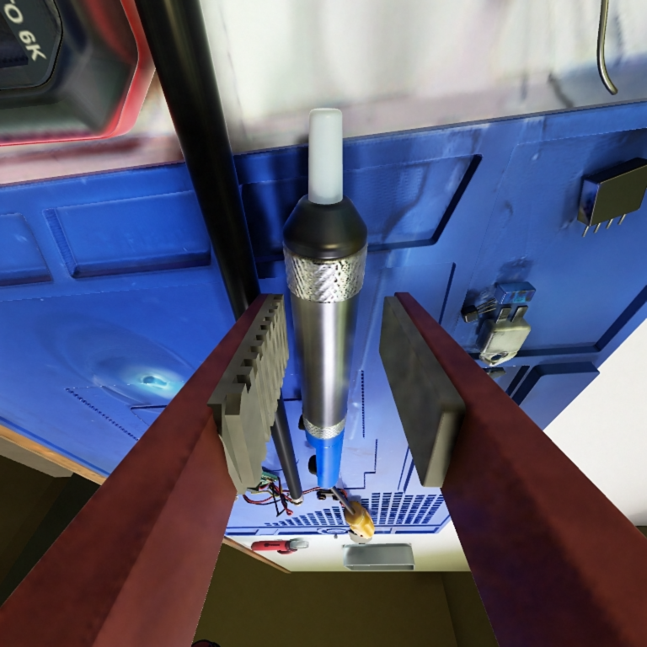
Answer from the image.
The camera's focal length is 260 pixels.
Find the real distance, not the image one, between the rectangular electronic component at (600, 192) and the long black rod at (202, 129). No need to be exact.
About 0.08 m.
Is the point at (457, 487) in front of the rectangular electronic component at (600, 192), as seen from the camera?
Yes.
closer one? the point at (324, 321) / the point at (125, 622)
The point at (125, 622).
